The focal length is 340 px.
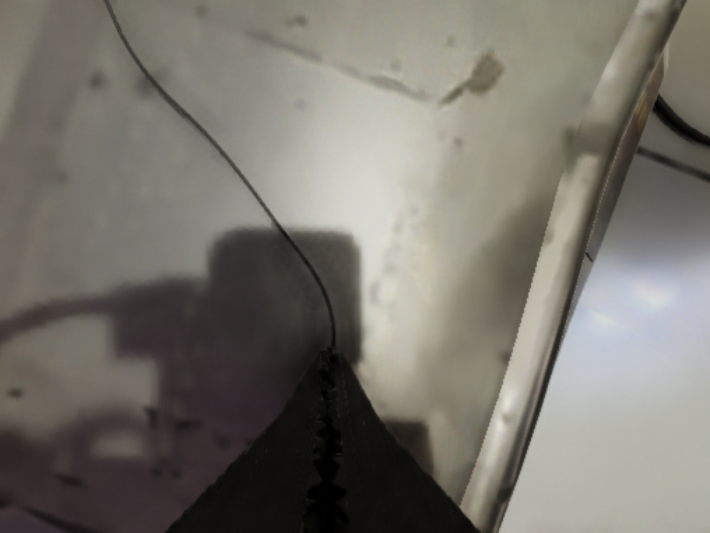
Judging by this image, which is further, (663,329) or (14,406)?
(663,329)

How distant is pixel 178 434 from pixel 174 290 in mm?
43

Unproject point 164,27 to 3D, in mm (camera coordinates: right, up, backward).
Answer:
(-56, 70, -96)

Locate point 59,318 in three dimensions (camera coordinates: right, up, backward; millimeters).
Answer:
(-87, -15, -94)

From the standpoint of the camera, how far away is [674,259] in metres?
0.252

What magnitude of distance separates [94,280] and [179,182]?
3.8 centimetres

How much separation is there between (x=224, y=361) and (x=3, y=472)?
71 millimetres

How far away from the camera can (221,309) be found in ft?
0.322

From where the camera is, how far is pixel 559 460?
0.247 m

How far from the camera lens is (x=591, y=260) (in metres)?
0.199

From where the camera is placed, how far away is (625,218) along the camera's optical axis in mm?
248

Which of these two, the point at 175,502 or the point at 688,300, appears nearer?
the point at 175,502

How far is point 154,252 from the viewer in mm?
96

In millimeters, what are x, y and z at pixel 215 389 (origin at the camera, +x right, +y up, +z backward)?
(-42, -36, -98)

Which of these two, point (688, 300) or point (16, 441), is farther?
point (688, 300)

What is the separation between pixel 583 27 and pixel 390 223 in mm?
84

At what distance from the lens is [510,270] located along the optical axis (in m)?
0.107

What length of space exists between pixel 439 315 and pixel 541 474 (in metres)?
0.220

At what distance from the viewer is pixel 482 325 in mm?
105

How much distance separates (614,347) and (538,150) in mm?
210

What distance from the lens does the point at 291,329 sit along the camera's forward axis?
0.328ft
